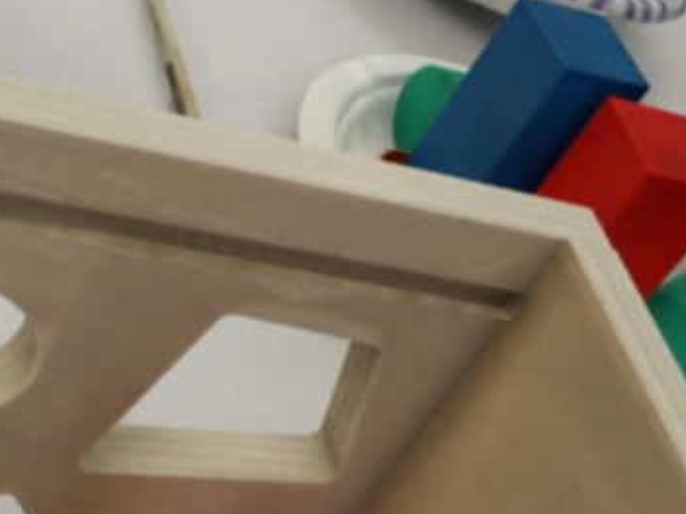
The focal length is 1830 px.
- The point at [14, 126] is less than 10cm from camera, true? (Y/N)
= N
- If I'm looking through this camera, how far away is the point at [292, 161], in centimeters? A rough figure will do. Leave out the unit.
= 24
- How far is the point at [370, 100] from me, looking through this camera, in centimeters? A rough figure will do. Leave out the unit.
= 54
